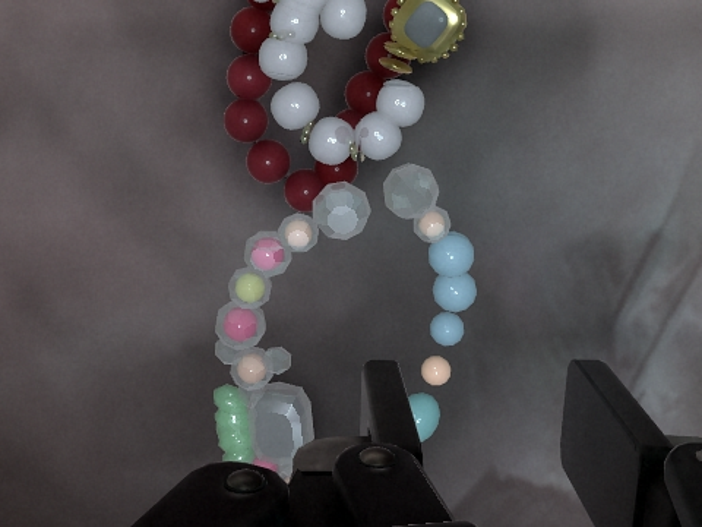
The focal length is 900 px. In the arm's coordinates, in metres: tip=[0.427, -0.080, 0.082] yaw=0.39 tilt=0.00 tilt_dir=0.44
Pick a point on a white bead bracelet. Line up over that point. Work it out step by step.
White bead bracelet: at (375, 126)
Going straight down, the gripper lands at: (436, 307)
Gap right in the picture ≈ -0.017 m
Gap up in the picture ≈ 0.047 m
Picture right, in the arm's axes = (cos(yaw), sin(yaw)) = (cos(0.39), sin(0.39)) = (0.925, 0.380)
Picture up, in the arm's axes = (-sin(yaw), cos(yaw)) = (-0.380, 0.925)
Move = gap right * picture right + gap up * picture up = -0.017 * (0.925, 0.380) + 0.047 * (-0.380, 0.925) = (-0.034, 0.037) m
New position = tip + move = (0.427, -0.080) + (-0.034, 0.037) = (0.393, -0.043) m
Distance to move = sqrt((-0.034)^2 + 0.037^2) = 0.050 m
Lined up to begin with (within 0.02 m)? 0.050 >= 0.02, so no
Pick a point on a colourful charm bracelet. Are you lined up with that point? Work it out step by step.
Colourful charm bracelet: at (261, 428)
Going straight down, the gripper lands at: (436, 307)
Gap right in the picture ≈ -0.044 m
Gap up in the picture ≈ -0.027 m
Picture right, in the arm's axes = (cos(yaw), sin(yaw)) = (cos(0.39), sin(0.39)) = (0.925, 0.380)
Picture up, in the arm's axes = (-sin(yaw), cos(yaw)) = (-0.380, 0.925)
Move = gap right * picture right + gap up * picture up = -0.044 * (0.925, 0.380) + (-0.027) * (-0.380, 0.925) = (-0.030, -0.042) m
New position = tip + move = (0.427, -0.080) + (-0.030, -0.042) = (0.397, -0.122) m
Distance to move = sqrt((-0.030)^2 + (-0.042)^2) = 0.052 m
Lined up (within 0.02 m)? 0.052 >= 0.02, so no
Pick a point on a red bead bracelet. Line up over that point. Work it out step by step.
Red bead bracelet: at (256, 18)
Going straight down, the gripper lands at: (436, 307)
Gap right in the picture ≈ -0.043 m
Gap up in the picture ≈ 0.069 m
Picture right, in the arm's axes = (cos(yaw), sin(yaw)) = (cos(0.39), sin(0.39)) = (0.925, 0.380)
Picture up, in the arm's axes = (-sin(yaw), cos(yaw)) = (-0.380, 0.925)
Move = gap right * picture right + gap up * picture up = -0.043 * (0.925, 0.380) + 0.069 * (-0.380, 0.925) = (-0.066, 0.047) m
New position = tip + move = (0.427, -0.080) + (-0.066, 0.047) = (0.361, -0.033) m
Distance to move = sqrt((-0.066)^2 + 0.047^2) = 0.081 m
Lined up to begin with (within 0.02 m)? 0.081 >= 0.02, so no
